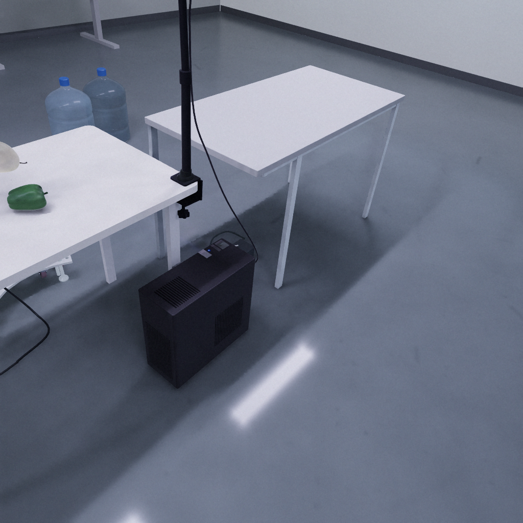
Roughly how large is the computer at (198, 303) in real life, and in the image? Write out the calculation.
Actual size ≈ 54.0 cm
Endpoints: (145, 349), (254, 257)
Apparent size = sqrt((254 - 145)^2 + (349 - 257)^2) = 143 px
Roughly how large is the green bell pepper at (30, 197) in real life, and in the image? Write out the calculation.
Actual size ≈ 9.6 cm
Endpoints: (7, 197), (44, 197)
Apparent size = 44 - 7 = 37 px
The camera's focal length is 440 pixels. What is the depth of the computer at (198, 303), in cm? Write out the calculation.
Distance from the camera = focal length * actual size / apparent size = 440 * 54.0 / 143 = 166.2 cm
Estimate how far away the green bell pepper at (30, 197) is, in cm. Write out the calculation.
Distance from the camera = focal length * actual size / apparent size = 440 * 9.6 / 37 = 114.2 cm
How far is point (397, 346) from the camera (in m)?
1.97
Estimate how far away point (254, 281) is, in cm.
221.3
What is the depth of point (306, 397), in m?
1.73
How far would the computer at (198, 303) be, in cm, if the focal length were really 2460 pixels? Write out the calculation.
Distance from the camera = focal length * actual size / apparent size = 2460 * 54.0 / 143 = 929.0 cm
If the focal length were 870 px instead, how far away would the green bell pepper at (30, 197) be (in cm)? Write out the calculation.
Distance from the camera = focal length * actual size / apparent size = 870 * 9.6 / 37 = 225.7 cm
